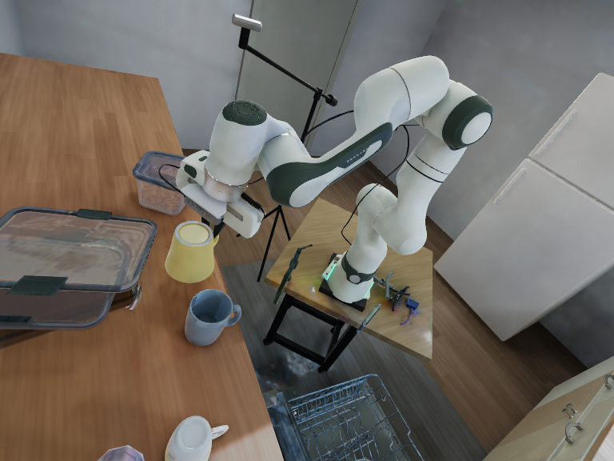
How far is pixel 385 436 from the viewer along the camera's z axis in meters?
1.034

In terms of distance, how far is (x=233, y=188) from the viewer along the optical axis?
57.3 centimetres

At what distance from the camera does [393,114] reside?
0.567 meters

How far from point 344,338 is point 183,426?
42.30 inches

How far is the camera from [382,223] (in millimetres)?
856

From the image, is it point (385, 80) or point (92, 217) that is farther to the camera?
point (92, 217)

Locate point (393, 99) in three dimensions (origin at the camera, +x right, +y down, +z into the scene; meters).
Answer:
(0.159, -0.240, 0.562)

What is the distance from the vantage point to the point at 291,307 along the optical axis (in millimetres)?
1943

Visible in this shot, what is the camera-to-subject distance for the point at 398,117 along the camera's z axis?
0.581 m

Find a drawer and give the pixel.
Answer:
[588, 434]

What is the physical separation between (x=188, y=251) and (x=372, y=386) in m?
1.500

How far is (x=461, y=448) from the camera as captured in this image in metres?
1.622

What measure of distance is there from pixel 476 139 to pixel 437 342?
6.096 feet

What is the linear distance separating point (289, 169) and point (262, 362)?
1381mm

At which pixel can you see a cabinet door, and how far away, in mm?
[548, 410], 1554 mm

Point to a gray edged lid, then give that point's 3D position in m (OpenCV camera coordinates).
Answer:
[41,235], at (-0.550, 0.011, 0.635)

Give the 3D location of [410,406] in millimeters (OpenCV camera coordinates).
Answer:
(576, 982, 1704)

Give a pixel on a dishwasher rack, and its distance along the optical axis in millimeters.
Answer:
(301, 419), 901 millimeters

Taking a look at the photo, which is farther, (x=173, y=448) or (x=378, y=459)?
(x=378, y=459)

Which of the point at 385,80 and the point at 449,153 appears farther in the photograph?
the point at 449,153

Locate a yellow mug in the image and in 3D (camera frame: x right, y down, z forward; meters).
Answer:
(187, 244), at (-0.247, 0.029, 0.633)

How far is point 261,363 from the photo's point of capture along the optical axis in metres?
1.613
